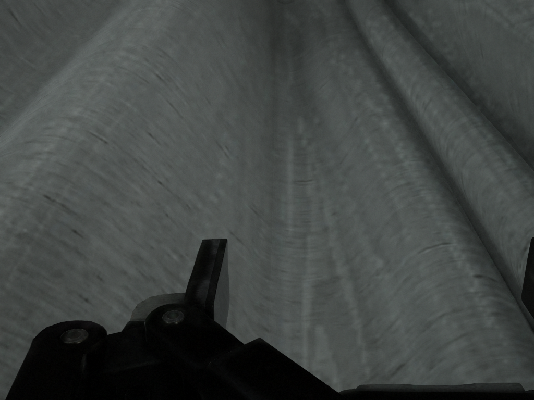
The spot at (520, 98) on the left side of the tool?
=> Nope.
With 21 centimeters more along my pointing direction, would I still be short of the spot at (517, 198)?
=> Nope.
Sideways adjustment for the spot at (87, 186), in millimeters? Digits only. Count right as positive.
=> -135
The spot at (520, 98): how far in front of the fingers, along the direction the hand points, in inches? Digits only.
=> 10.8
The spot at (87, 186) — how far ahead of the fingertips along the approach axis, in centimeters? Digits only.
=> 14.9
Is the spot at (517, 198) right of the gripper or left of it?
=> right
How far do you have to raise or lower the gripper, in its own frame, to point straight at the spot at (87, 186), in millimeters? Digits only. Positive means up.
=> -33
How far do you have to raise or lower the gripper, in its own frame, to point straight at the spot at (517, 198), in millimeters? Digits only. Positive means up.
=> -47
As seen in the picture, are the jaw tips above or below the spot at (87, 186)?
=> Below.
